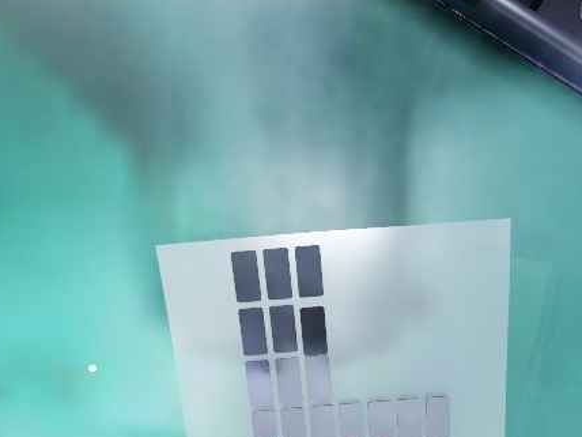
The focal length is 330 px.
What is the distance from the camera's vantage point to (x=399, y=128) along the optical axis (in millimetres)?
102

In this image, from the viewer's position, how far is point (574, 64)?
0.088 m

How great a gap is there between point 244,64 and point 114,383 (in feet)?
0.390

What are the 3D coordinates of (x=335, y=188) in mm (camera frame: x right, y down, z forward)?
(14, -10, 107)

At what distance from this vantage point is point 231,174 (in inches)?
4.19

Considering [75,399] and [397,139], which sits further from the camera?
[75,399]

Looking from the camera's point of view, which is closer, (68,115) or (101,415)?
(68,115)

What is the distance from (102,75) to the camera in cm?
10.0

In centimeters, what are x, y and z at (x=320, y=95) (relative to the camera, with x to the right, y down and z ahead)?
(0.9, -3.8, 10.0)

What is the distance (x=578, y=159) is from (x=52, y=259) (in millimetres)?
175

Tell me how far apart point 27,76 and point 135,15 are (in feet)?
0.123

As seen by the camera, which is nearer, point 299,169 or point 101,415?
point 299,169

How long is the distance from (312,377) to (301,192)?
0.066m

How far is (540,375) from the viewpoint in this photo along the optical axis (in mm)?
121

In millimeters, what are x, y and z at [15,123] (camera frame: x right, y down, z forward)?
(-84, -30, 104)

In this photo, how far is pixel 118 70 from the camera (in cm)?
10.0

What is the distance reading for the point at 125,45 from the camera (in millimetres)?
98

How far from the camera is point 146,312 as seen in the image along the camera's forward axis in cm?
11.8

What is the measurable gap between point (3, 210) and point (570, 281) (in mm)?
190

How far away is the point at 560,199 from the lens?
4.17 inches

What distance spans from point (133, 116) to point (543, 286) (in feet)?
0.480
